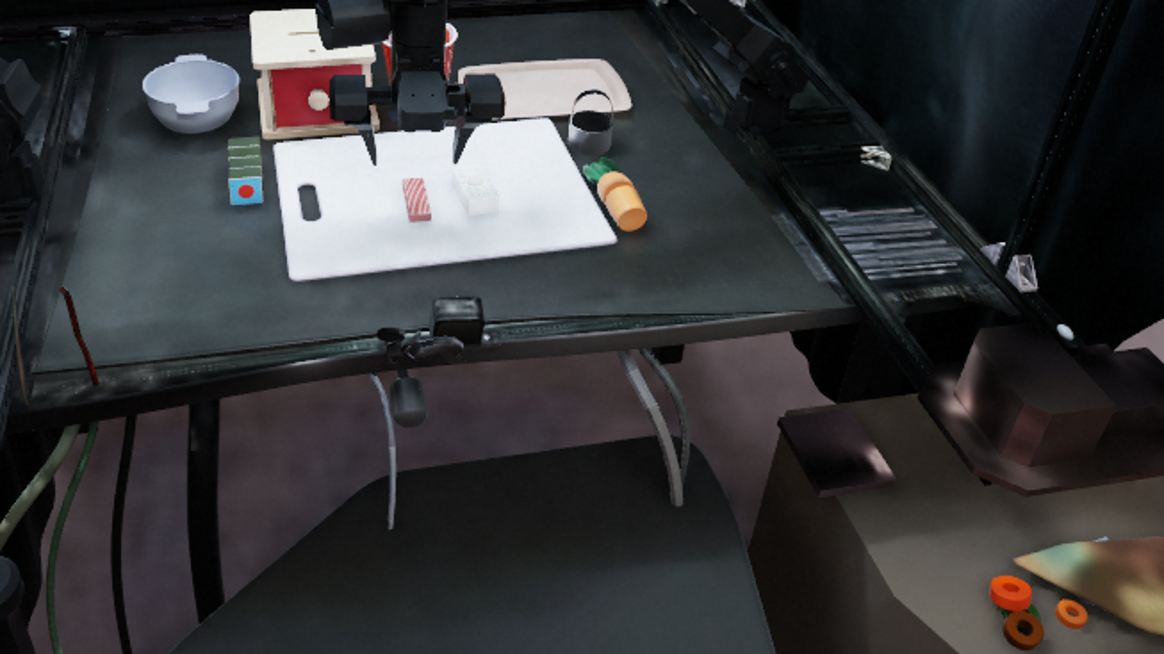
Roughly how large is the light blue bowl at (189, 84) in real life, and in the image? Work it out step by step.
Actual span ≈ 11.2 cm
Edge pixels: (146, 94), (238, 94)
Apparent span = 238 - 146 = 92 px
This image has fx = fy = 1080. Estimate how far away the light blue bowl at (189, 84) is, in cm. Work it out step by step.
Depth = focal length · actual span / apparent span = 1080 · 11.2 / 92 = 131.5 cm
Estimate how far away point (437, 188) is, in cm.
127.4
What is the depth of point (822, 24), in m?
1.616
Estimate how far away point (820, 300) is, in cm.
113.8
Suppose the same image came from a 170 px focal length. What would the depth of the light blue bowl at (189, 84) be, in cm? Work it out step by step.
Depth = focal length · actual span / apparent span = 170 · 11.2 / 92 = 20.7 cm
